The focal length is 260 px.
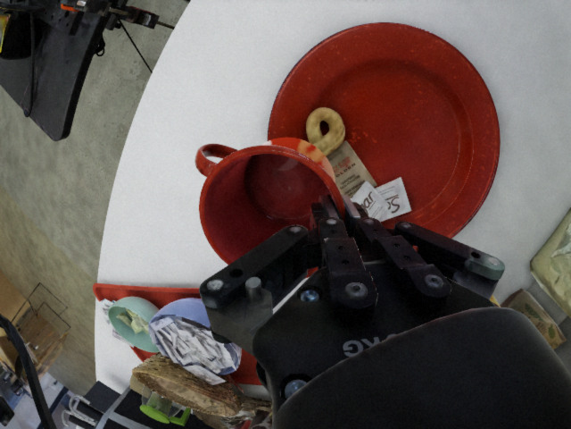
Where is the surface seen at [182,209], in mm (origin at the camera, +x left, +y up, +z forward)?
(135, 6, 327)

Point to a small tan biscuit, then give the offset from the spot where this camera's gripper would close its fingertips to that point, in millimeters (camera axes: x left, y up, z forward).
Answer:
[322,114], offset (-5, 92, 67)

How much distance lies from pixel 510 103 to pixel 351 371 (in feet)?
1.136

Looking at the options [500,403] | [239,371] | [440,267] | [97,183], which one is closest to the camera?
[500,403]

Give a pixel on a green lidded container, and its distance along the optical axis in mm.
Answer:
(157, 413), 451 mm

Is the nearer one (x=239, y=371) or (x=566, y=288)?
(x=566, y=288)

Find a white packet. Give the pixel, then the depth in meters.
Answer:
(401, 205), 0.276 meters

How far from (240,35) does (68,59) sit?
25.2 centimetres

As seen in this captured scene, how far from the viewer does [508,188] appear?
25.4 cm

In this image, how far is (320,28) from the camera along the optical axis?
8.57 inches

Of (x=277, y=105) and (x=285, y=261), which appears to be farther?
(x=277, y=105)

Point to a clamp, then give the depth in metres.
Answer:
(141, 17), 0.245 metres

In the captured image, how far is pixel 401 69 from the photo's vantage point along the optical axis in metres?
0.220

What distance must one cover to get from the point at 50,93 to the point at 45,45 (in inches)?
3.23

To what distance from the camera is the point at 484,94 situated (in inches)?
7.85

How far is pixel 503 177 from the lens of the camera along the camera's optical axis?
25.0cm

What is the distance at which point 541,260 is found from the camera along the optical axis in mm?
267

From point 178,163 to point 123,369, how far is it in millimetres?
717

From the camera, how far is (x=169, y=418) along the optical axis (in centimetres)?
46.7

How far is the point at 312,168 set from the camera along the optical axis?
137 mm

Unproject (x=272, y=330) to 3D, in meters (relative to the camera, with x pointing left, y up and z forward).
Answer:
(0.004, -0.032, 0.068)
